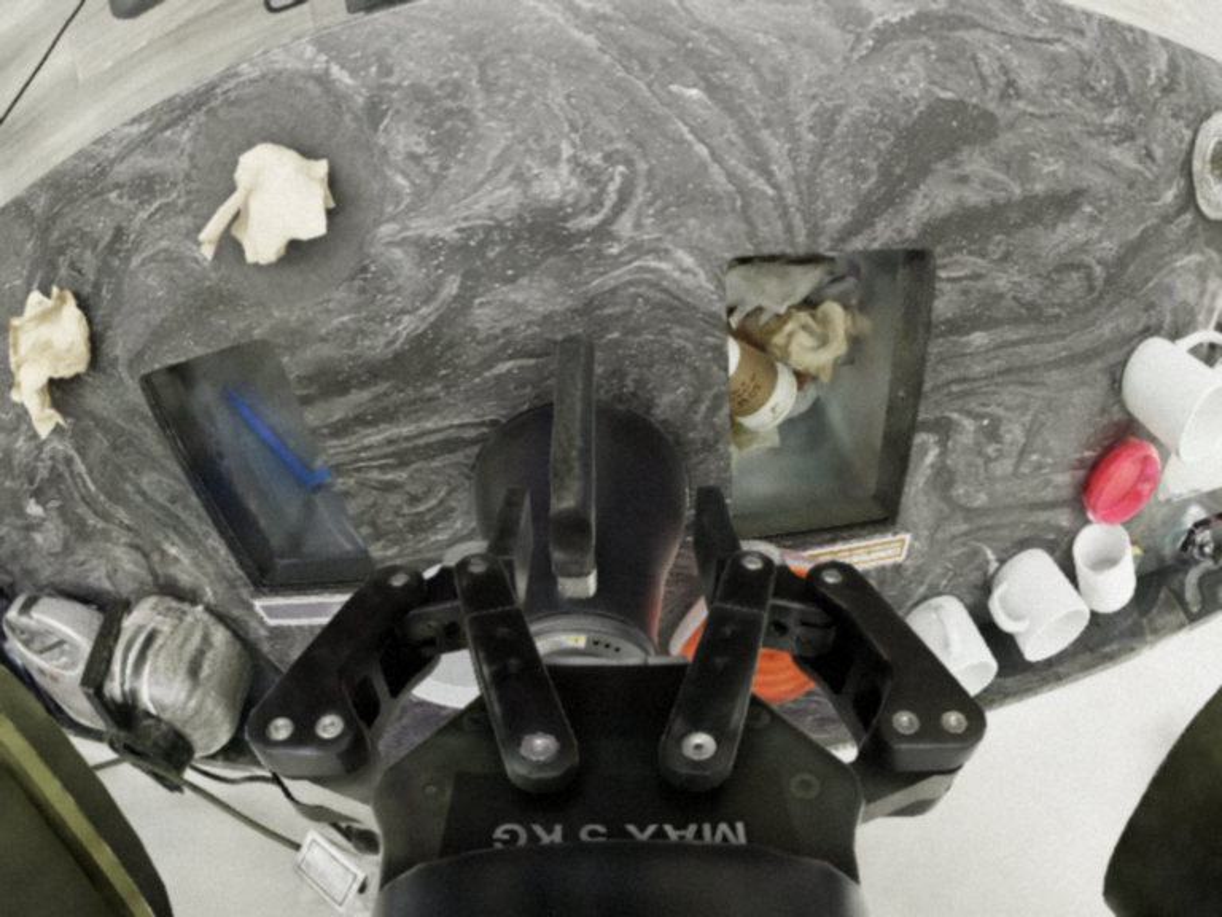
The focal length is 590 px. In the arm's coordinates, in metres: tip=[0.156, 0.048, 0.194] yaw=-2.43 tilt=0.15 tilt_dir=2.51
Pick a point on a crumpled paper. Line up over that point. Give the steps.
Crumpled paper: at (271, 183)
Going straight down, the gripper lands at: (601, 294)
Error right in the image ≈ -0.182 m
Error up in the image ≈ 0.091 m
Image right, in the arm's axes = (cos(yaw), sin(yaw)) = (cos(-2.43), sin(-2.43)) = (-0.757, -0.653)
Image up, in the arm's axes = (-sin(yaw), cos(yaw)) = (0.653, -0.757)
Move = error right · image right + error up · image up = -0.182 · (-0.757, -0.653) + 0.091 · (0.653, -0.757) = (0.197, 0.050) m
Target = tip + move = (0.156, 0.048) + (0.197, 0.050) = (0.353, 0.098) m
Distance to move = √(0.197² + 0.050²) = 0.203 m
Lined up before the move (within 0.02 m)? 0.203 ≥ 0.02, so no
